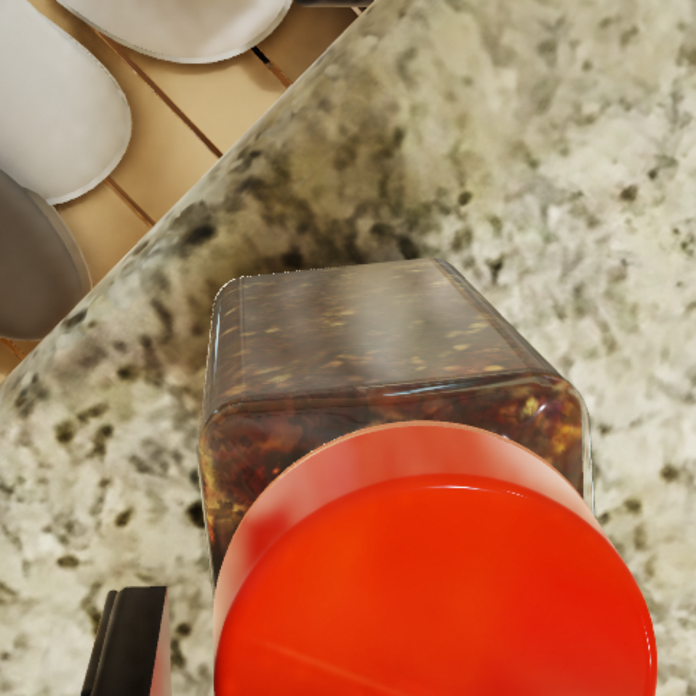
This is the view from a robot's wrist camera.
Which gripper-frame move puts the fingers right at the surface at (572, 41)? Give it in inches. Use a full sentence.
Relative to the gripper's fingertips, the surface at (572, 41) is positioned 1.5 inches right, 3.0 inches up and 5.1 inches forward.

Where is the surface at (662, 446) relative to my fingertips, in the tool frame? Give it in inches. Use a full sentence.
The fingertips will meet the surface at (662, 446) after a gripper-frame move of 2.6 inches right, 0.7 inches down and 5.1 inches forward.

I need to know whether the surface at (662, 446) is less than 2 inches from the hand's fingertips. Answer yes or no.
no

